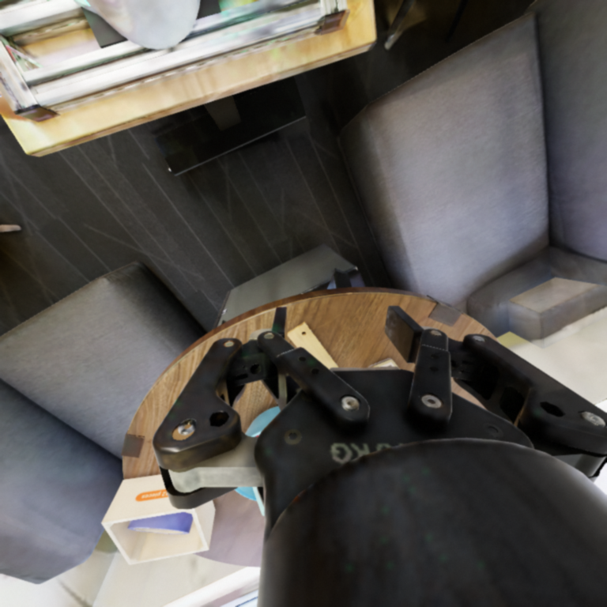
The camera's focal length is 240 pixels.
From the viewpoint of this photo, pixel (388, 200) is 94.7 cm away.
The segment joining pixel (104, 217) and pixel (201, 5) has a length of 116.3 cm.
The distance between the lens and pixel (224, 140) is 99.3 cm.
The scene depth at pixel (141, 163) is 109.1 cm.
The distance between the lens and pixel (104, 217) is 115.4 cm.
